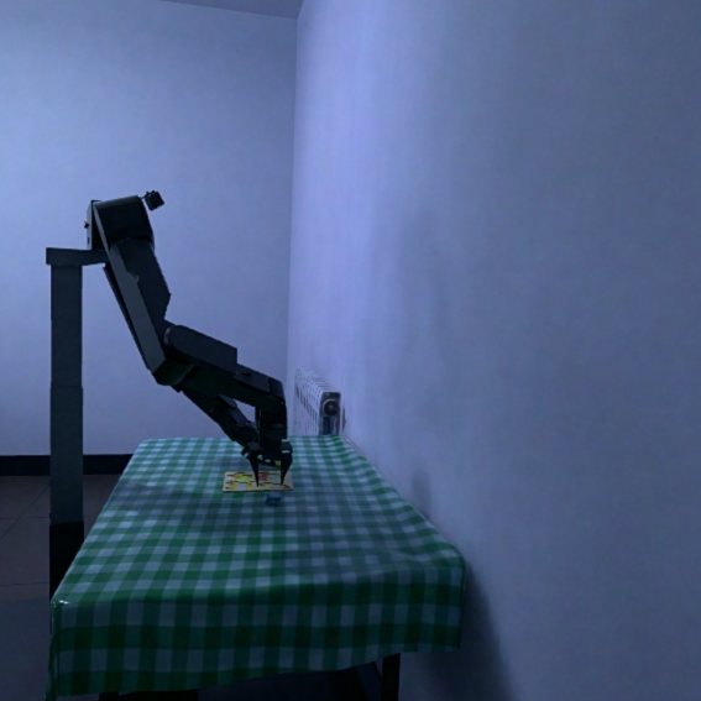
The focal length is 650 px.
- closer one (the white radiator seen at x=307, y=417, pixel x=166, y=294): Pixel x=166, y=294.
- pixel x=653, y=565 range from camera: 71.6 cm.
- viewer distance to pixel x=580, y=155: 88.5 cm.
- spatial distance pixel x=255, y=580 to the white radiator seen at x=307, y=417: 161.8 cm.
